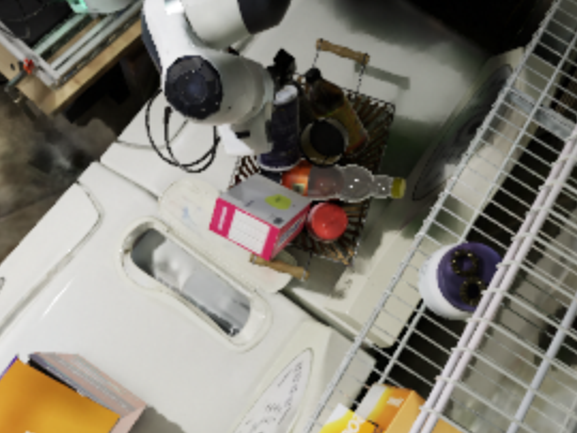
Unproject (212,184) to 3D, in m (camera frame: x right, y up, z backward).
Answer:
(-0.151, 0.063, -1.144)

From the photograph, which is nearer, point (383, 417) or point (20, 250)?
point (383, 417)

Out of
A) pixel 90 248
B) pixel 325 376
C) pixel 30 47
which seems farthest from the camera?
pixel 30 47

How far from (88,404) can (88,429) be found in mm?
33

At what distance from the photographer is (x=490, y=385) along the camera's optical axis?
1157mm

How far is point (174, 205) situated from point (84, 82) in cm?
47.2

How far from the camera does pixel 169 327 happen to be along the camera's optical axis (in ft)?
3.474

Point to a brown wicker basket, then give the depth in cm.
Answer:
(362,60), 109.8 cm

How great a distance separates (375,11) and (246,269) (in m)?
0.637

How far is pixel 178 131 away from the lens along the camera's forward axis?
46.46 inches

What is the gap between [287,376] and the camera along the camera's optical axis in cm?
100.6

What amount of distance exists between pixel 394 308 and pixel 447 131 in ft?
1.294

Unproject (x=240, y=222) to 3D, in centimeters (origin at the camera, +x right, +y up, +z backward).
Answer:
(-8.0, -1.1, -95.3)

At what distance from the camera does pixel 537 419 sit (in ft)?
3.045

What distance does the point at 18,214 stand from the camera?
1.990 meters

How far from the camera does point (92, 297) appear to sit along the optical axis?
105.9cm

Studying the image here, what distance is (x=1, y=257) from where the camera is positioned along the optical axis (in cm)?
194.7

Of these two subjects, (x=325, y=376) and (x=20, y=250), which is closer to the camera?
(x=325, y=376)
